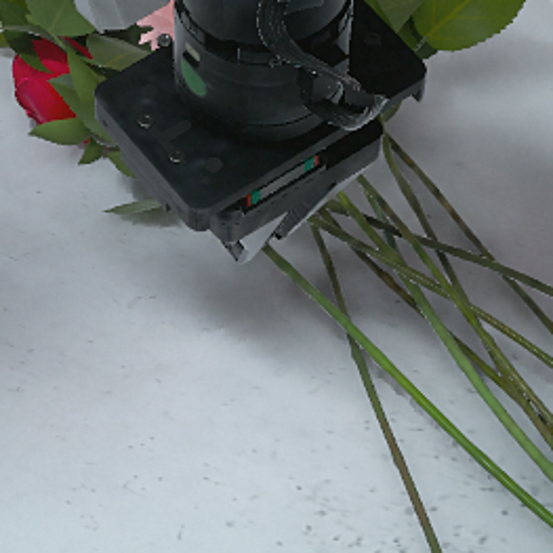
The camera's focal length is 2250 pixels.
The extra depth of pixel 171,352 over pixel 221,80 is 116 mm.
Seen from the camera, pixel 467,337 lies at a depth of 875 mm.
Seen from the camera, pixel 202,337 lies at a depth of 867 mm.
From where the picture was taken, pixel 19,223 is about 925 mm away.
